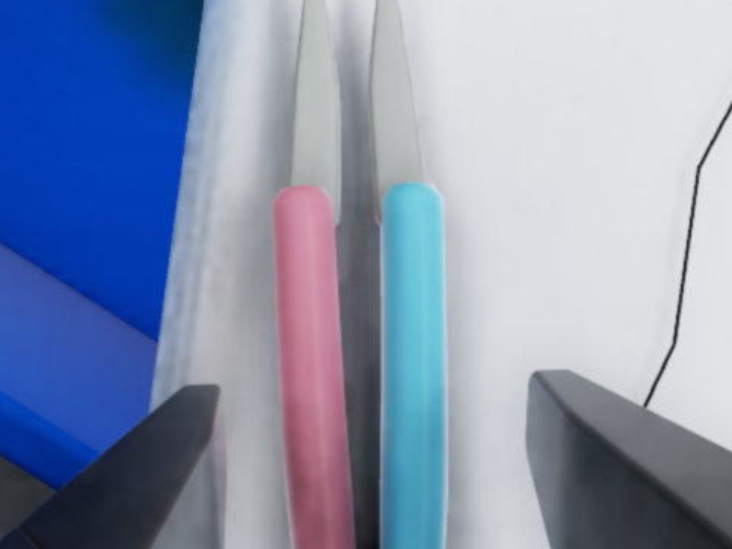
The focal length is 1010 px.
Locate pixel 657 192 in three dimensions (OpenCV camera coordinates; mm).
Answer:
(37, -11, 129)

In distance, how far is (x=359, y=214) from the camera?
4.98 inches

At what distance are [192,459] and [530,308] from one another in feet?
0.18

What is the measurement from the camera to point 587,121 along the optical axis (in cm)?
12.8

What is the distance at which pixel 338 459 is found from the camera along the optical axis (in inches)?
4.51

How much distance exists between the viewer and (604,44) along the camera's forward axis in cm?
12.9

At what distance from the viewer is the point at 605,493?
0.290ft

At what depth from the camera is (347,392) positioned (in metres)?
0.13

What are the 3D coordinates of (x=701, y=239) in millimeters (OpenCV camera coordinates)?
(42, -5, 129)

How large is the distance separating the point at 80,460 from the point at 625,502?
40.6cm

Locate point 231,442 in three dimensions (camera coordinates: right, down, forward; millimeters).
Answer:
(-17, 21, 125)

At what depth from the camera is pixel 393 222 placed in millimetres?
116

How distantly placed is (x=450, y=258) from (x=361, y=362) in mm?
17

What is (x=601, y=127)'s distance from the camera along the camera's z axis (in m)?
0.13

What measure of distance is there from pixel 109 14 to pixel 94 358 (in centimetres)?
35.3

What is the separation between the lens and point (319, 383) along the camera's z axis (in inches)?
4.48

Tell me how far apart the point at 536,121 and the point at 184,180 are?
0.04m

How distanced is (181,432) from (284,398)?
0.03m
